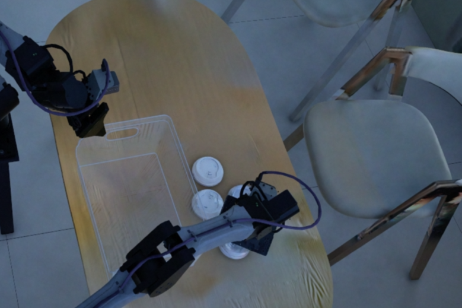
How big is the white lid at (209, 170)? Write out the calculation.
Physical size ≈ 7.8 cm
Endpoints: (192, 170), (222, 170)
Size in the image = 222 - 192 = 30 px
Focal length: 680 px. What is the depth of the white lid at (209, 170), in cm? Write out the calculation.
Depth = focal length × physical size / size in the image = 680 × 7.8 / 30 = 176.8 cm
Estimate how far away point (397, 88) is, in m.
2.168
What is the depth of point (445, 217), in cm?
198.1
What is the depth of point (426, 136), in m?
2.139
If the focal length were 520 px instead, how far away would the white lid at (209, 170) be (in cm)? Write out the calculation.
Depth = focal length × physical size / size in the image = 520 × 7.8 / 30 = 135.2 cm
